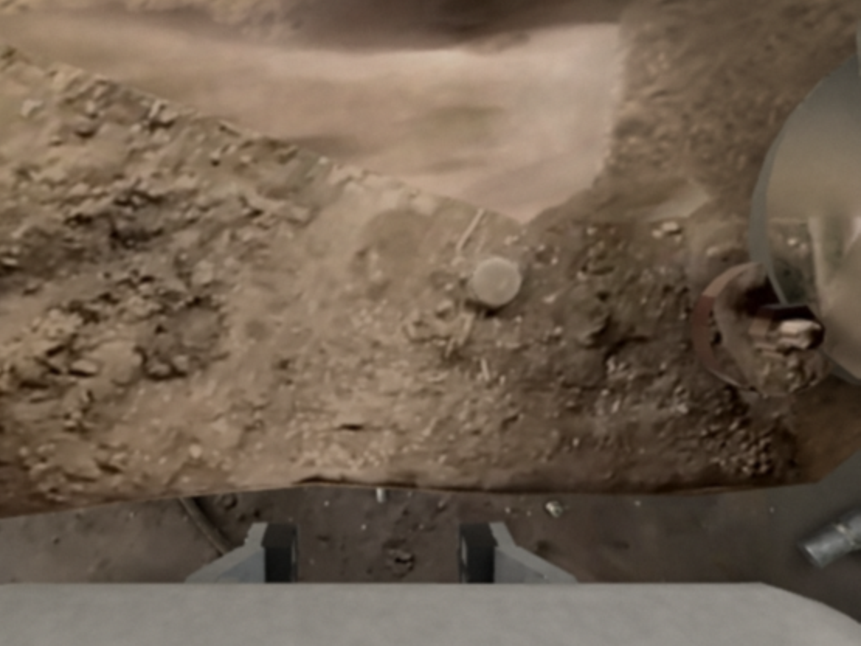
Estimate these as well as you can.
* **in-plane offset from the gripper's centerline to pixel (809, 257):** right: 16.3 cm; up: 9.1 cm
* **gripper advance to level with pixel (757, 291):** 4.0 cm
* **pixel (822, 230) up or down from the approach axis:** up
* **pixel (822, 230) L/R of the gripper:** right
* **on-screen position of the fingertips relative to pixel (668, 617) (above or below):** above
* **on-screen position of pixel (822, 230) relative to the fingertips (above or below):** above
